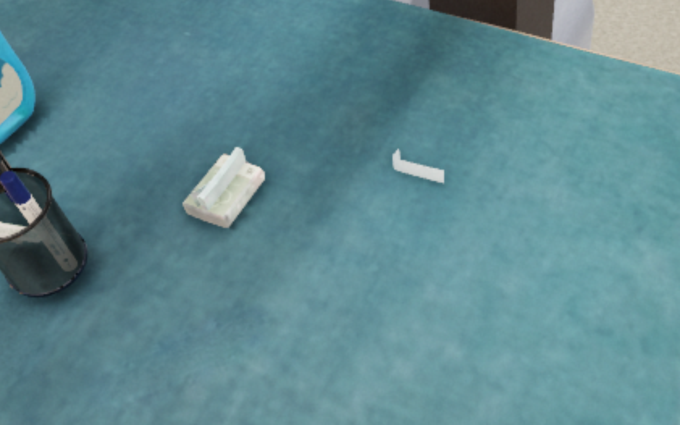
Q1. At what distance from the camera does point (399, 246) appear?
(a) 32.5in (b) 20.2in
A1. a

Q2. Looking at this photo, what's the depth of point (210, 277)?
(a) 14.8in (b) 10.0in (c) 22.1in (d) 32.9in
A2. d

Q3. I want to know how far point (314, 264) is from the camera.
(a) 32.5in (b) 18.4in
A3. a

